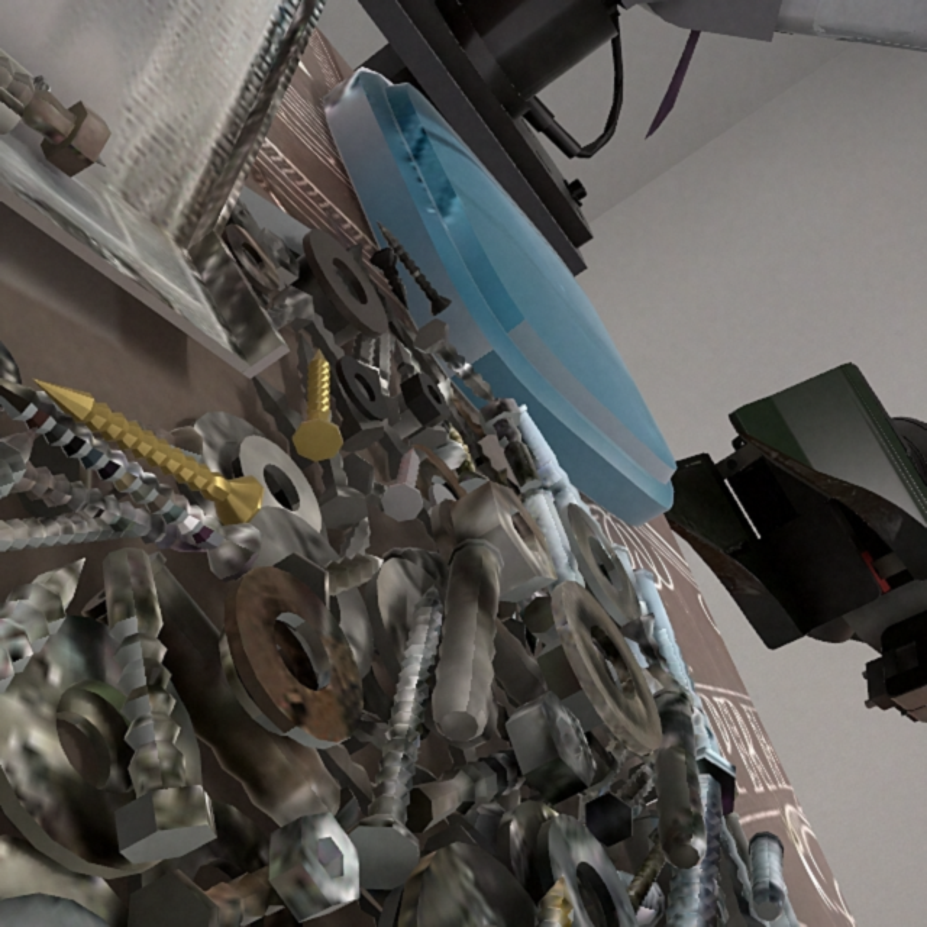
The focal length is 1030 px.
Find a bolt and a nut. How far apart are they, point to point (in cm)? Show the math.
Bolt: at (177, 819), depth ≈ 6.9 cm
Nut: at (309, 871), depth ≈ 7.7 cm
Offset in the image plane ≈ 1.0 cm
Depth offset = 7.7 - 6.9 = 0.8 cm
Straight-line distance = √(offset in the image plane² + depth offset²) = √(1.0² + 0.8²) = 1.3 cm
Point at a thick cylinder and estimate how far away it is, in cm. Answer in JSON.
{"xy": [465, 684], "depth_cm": 11.0}
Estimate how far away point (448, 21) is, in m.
0.435
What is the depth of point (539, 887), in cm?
10.4
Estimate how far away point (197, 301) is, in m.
0.128
